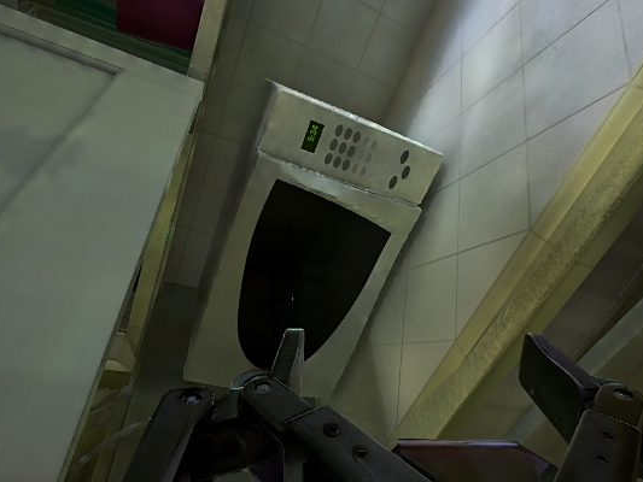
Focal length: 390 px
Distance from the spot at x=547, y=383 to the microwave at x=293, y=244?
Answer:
0.419m
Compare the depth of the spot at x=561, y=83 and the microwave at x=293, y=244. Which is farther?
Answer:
the microwave at x=293, y=244
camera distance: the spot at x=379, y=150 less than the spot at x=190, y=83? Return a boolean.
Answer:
false
